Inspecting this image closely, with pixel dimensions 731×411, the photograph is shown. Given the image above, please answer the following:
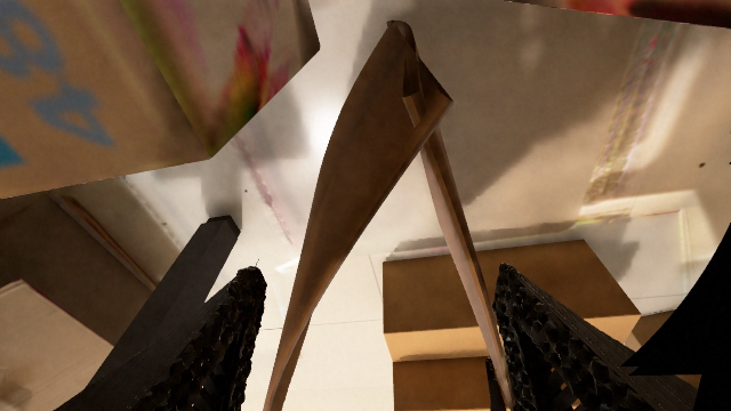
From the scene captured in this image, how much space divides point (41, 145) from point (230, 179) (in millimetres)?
389

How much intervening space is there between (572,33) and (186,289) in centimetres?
52.1

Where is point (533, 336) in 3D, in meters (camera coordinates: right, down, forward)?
(0.048, 0.038, 0.086)

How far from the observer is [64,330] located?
0.368 metres

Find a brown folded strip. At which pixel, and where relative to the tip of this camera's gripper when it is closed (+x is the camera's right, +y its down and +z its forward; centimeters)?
[372, 113], offset (-0.2, -6.3, 0.7)

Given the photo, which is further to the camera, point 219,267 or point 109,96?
point 219,267

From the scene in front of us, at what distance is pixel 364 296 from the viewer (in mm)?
598

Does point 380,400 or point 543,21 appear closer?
point 543,21

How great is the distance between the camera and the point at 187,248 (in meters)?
0.424

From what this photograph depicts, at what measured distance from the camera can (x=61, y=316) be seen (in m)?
0.361

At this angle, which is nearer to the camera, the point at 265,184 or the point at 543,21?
the point at 543,21

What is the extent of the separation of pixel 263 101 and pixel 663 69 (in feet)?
1.439

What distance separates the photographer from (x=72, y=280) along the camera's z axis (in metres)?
0.477

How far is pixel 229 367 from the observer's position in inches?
3.64

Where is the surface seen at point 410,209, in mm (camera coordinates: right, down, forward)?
(69, 6, 457)

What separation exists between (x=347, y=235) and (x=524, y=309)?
5.9 centimetres

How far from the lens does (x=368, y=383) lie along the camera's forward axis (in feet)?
2.797

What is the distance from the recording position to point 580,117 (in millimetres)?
360
